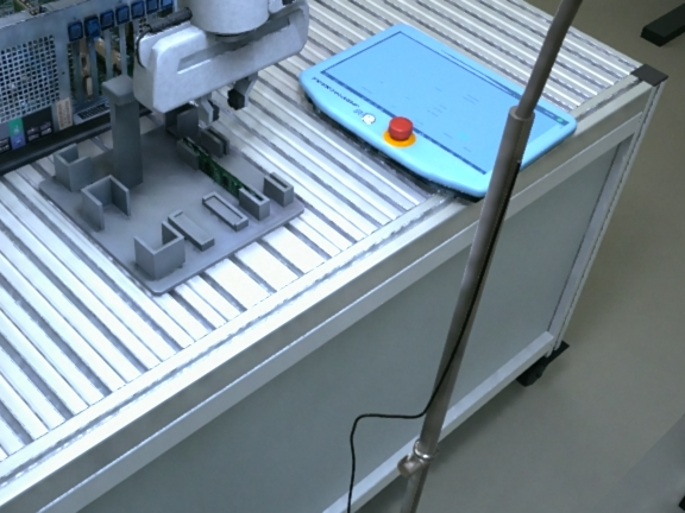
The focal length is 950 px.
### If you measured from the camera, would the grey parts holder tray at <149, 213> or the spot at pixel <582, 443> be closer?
The grey parts holder tray at <149, 213>

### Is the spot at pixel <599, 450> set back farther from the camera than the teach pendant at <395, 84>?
Yes

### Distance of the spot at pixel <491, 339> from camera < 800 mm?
No

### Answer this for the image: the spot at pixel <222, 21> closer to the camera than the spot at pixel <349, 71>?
Yes

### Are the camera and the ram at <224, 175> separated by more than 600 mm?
Yes

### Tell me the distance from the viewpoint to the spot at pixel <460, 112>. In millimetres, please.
1163 mm

